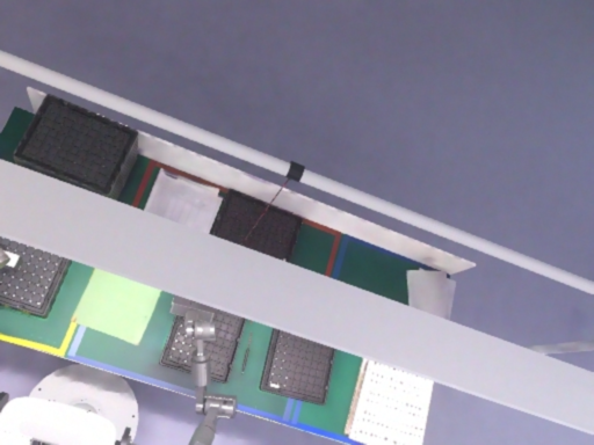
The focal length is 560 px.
Could you work out the distance between the white sheet at (207, 187) and the spot at (26, 203)? Answer in m. Round it.
Answer:
1.5
The spot at (26, 203) — depth? Answer in m. Round it.
Answer:
1.0
Please determine how far apart the spot at (258, 277) and the spot at (350, 389) are. Answer in m. Round it.
Answer:
1.5
Along the camera's optical axis, how much farther is the spot at (215, 187) than the spot at (48, 335)? Answer in m. Round it.
Answer:
0.4
Quick one: the spot at (350, 389) or the spot at (173, 250), which is farther out from the camera?
Answer:
spot at (350, 389)
